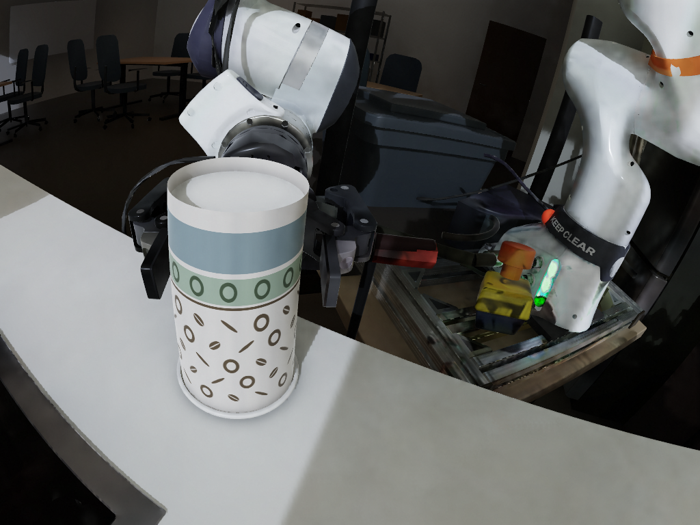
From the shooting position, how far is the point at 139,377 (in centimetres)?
17.3

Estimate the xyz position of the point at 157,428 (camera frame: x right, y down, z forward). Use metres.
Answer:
(-0.099, 0.085, 0.152)

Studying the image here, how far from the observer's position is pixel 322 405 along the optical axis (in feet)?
0.615

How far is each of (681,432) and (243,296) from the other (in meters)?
1.328

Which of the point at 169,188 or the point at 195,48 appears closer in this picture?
the point at 169,188

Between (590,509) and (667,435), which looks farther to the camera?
(667,435)

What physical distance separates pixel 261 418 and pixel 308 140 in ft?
0.761

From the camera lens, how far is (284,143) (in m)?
0.254

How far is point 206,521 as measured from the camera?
0.120m

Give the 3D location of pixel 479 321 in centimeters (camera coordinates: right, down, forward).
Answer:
(14.2, 6.5, 37.1)

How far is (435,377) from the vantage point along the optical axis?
21.8cm

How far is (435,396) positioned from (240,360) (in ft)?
0.401

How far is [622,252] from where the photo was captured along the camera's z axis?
37.2 centimetres

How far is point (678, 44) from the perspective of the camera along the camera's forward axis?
0.199 m

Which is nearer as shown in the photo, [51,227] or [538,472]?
[538,472]

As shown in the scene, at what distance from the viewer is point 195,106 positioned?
0.860 feet

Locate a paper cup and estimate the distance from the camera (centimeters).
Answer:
(219, 279), 12.4 centimeters

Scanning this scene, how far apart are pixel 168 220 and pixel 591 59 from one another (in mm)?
477
